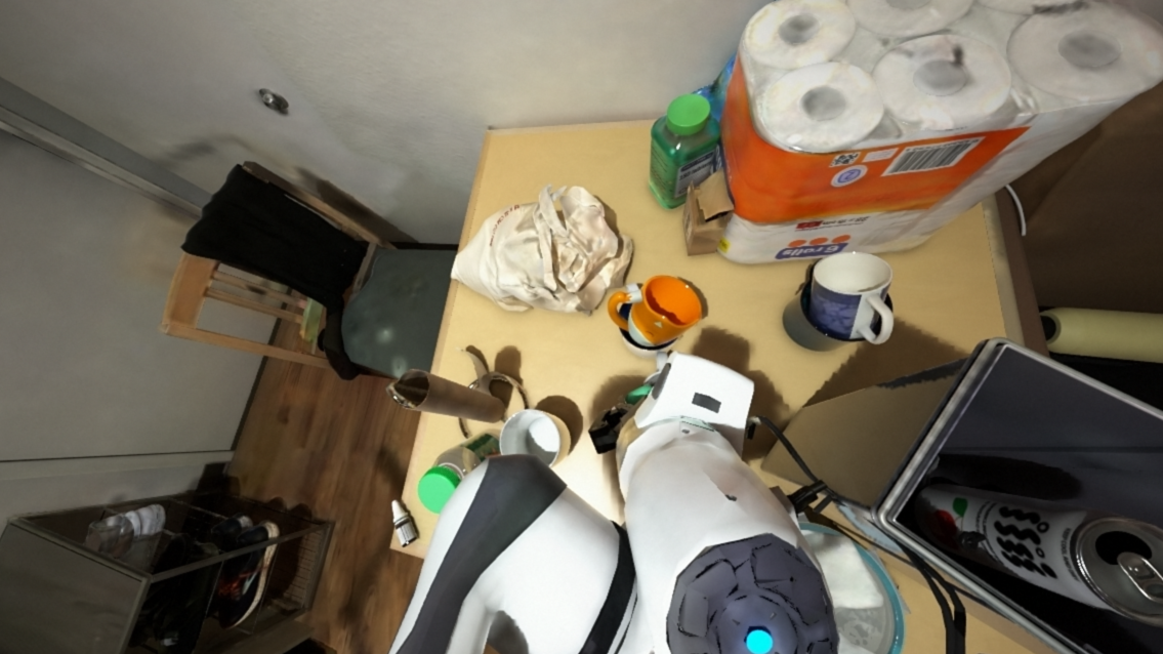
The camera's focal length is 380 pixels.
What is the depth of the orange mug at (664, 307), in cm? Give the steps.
Actual size ≈ 11.6 cm
Edges: (619, 326), (696, 294)
Size in the image = √((696 − 619)² + (326 − 294)²) = 83 px
Depth = focal length × actual size ÷ size in the image = 380 × 11.6 ÷ 83 = 53.1 cm
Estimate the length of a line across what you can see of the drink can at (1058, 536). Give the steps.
Actual size ≈ 5.8 cm
Edges: (1044, 588), (1067, 504)
Size in the image = √((1067 − 1044)² + (588 − 504)²) = 87 px
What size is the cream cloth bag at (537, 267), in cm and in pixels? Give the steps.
Actual size ≈ 25.5 cm
Edges: (497, 304), (603, 208)
Size in the image = √((603 − 497)² + (304 − 208)²) = 143 px
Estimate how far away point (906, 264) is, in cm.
58.9
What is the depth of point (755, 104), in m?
0.425
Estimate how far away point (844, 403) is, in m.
0.422
